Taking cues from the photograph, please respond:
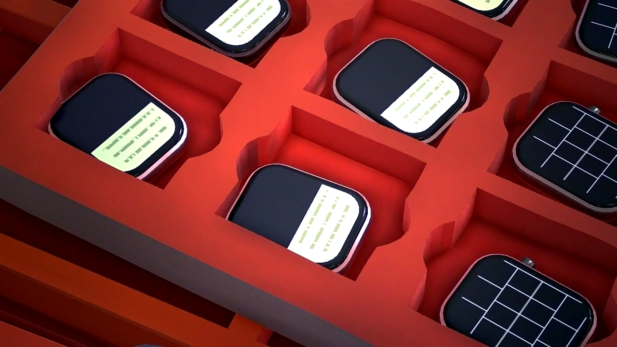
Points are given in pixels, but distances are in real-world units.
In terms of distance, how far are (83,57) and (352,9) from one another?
0.113 metres

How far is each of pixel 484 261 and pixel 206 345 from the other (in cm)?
10.7

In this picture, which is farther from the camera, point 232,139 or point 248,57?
point 248,57

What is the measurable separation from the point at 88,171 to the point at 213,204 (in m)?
0.050

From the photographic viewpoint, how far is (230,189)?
494 millimetres

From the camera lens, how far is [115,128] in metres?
0.519

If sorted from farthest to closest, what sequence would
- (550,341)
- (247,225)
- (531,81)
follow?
1. (531,81)
2. (247,225)
3. (550,341)

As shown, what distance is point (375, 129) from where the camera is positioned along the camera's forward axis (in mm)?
511

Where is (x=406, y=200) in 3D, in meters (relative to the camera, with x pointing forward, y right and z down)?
(0.491, 0.037, 0.010)

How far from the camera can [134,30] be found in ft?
1.775

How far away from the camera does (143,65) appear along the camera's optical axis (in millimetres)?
553

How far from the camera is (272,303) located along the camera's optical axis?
0.469m

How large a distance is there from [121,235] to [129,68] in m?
0.092

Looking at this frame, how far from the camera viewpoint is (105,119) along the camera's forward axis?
522mm

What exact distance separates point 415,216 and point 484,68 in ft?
0.314

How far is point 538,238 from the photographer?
0.499 m

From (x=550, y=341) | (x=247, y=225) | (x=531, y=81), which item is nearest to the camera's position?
(x=550, y=341)

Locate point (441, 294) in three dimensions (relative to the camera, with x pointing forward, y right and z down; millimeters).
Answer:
(490, 50, 45)

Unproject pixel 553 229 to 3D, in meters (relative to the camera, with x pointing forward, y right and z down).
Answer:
(0.490, 0.091, 0.021)

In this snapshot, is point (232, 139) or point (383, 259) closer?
point (383, 259)

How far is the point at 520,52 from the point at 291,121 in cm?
9.8

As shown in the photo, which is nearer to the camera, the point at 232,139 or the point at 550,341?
the point at 550,341

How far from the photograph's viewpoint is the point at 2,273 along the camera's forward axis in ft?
1.664
